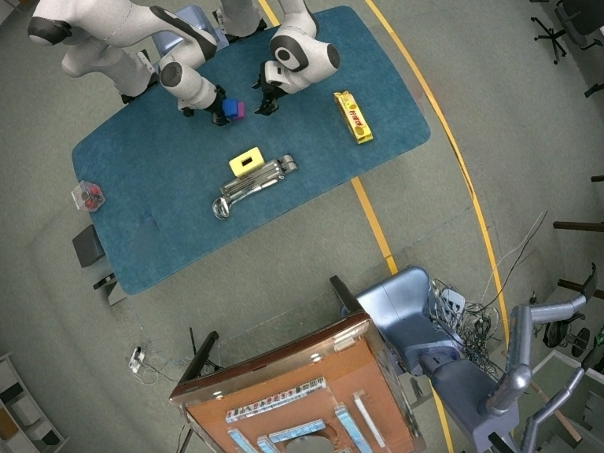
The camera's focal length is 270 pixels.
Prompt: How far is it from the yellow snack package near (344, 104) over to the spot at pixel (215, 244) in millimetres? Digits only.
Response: 679

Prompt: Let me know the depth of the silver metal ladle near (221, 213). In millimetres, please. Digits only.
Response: 934

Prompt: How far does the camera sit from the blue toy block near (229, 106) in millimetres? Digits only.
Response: 846

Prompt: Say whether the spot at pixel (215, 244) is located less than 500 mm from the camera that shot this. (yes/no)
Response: no

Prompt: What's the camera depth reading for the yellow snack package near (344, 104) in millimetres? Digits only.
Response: 900

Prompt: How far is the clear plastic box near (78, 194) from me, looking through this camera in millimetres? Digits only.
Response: 800

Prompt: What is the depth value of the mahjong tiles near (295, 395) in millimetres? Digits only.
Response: 936

